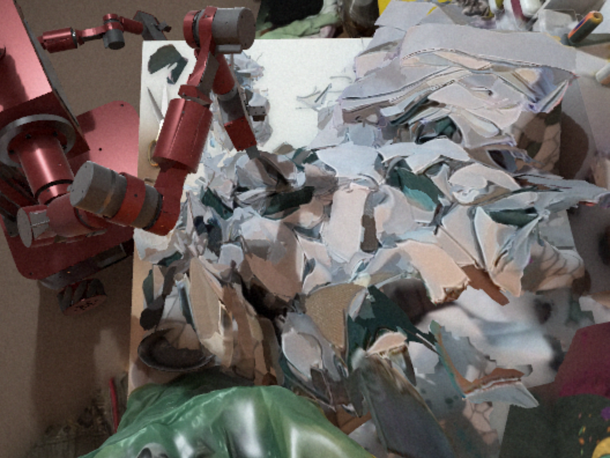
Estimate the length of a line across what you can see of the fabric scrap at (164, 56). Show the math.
True size ≈ 9.7 cm
Edges: (147, 71), (175, 48)
Size in the image = √((175 - 147)² + (71 - 48)²) = 36 px
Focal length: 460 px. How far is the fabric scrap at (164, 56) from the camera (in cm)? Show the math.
Depth = focal length · true size / size in the image = 460 · 9.7 / 36 = 123.9 cm
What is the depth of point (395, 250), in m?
0.819
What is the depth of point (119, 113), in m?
1.745
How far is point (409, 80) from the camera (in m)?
0.981
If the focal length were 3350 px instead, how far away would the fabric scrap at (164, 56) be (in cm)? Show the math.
Depth = focal length · true size / size in the image = 3350 · 9.7 / 36 = 902.6 cm
